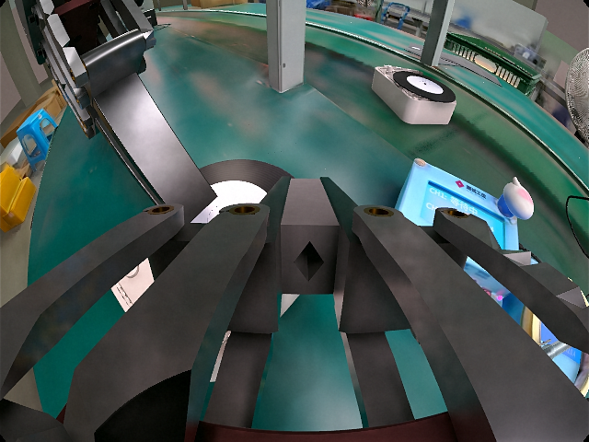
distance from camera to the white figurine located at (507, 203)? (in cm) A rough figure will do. Looks like 14 cm.
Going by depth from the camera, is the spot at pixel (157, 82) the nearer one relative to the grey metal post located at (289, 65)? No
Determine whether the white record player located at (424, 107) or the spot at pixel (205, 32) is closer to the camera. The white record player located at (424, 107) is nearer the lens.
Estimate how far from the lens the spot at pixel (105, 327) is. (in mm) 143 mm or so.
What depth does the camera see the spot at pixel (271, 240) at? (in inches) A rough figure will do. Close to 2 in.
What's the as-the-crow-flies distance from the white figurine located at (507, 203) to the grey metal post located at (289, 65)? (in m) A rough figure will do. About 0.31 m, straight-line.
